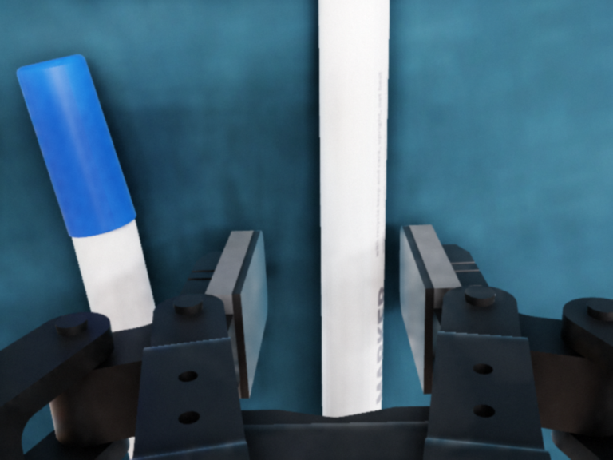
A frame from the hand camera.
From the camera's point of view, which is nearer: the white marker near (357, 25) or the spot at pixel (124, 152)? The white marker near (357, 25)
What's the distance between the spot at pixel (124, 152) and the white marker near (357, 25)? Approximately 6.2 cm
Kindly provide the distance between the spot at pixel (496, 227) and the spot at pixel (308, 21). Approximately 6.5 cm
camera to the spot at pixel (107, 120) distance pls Approximately 15.8 cm
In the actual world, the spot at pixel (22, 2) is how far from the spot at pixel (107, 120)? Approximately 3.1 cm
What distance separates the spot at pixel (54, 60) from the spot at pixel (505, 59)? Approximately 9.6 cm
